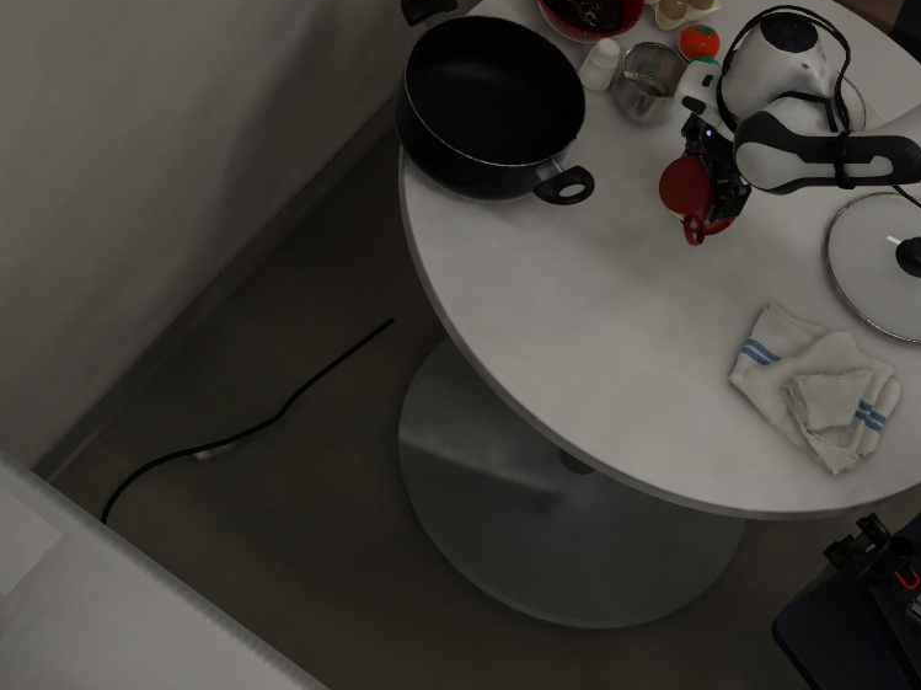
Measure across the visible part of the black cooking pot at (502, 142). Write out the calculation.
Actual span ≈ 25.3 cm
Edge pixels: (397, 88), (585, 97)
Span in the image = √((585 − 397)² + (97 − 88)²) = 188 px
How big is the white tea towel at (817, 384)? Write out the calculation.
Actual span ≈ 21.4 cm
Edge pixels: (752, 331), (879, 434)
Span in the image = √((879 − 752)² + (434 − 331)²) = 164 px
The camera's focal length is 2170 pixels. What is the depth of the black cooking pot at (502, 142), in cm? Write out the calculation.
Distance = focal length × actual span ÷ span in the image = 2170 × 25.3 ÷ 188 = 292.0 cm
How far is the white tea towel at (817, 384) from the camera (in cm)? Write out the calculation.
Distance = focal length × actual span ÷ span in the image = 2170 × 21.4 ÷ 164 = 283.2 cm
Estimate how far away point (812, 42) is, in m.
2.552
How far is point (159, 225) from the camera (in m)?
2.973
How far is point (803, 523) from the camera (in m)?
3.657
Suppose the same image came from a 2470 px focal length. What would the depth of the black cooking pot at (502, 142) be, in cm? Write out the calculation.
Distance = focal length × actual span ÷ span in the image = 2470 × 25.3 ÷ 188 = 332.4 cm
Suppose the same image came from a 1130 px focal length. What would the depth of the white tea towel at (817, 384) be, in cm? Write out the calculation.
Distance = focal length × actual span ÷ span in the image = 1130 × 21.4 ÷ 164 = 147.5 cm
